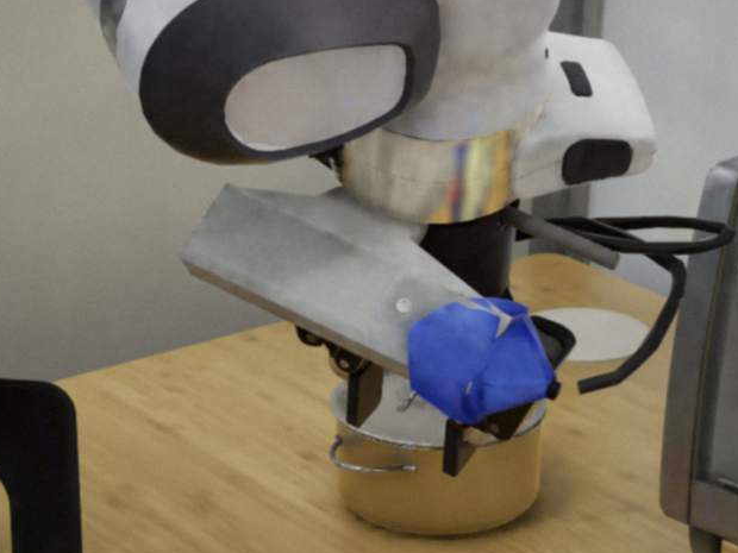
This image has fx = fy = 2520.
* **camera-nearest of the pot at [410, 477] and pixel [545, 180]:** Pixel [545, 180]
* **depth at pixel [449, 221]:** 1.00 metres
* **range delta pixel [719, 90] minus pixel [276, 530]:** 0.32 metres
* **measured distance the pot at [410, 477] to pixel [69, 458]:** 0.24 metres
